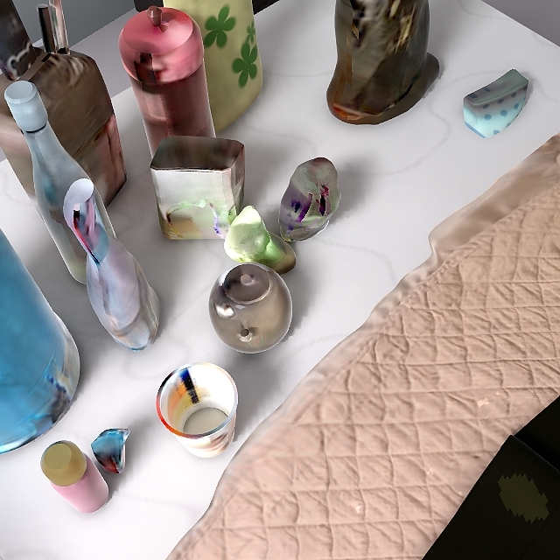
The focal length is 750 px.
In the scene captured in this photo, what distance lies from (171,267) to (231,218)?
89 millimetres

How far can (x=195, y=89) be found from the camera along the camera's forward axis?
810 mm

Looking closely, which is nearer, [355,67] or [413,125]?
[355,67]

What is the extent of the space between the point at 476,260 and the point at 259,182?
277 millimetres

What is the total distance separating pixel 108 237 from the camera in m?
0.715

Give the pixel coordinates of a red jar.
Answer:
(171, 45)

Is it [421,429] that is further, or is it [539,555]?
[421,429]

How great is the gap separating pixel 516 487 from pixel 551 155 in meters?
0.376

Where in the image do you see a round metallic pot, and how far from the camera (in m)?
(235, 332), 0.742 m

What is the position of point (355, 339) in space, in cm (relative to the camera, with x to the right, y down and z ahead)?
(7.6, 5.9, 75.2)

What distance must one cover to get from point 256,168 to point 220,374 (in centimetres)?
32.7

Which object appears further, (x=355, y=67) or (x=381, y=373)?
(x=355, y=67)

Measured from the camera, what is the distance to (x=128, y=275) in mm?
728

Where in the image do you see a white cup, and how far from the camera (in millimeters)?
(199,414), 746 millimeters

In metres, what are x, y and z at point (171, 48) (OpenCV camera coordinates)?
(-0.109, -0.234, 0.758)

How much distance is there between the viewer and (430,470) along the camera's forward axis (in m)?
0.704

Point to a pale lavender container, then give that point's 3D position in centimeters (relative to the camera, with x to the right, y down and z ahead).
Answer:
[130,292], at (-14.7, 1.2, 73.8)

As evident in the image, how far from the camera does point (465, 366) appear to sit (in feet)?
2.491

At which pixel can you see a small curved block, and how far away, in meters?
[491,120], 0.940 meters

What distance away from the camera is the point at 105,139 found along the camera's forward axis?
837 mm

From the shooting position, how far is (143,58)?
2.490ft

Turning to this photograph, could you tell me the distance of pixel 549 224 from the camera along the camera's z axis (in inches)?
32.51
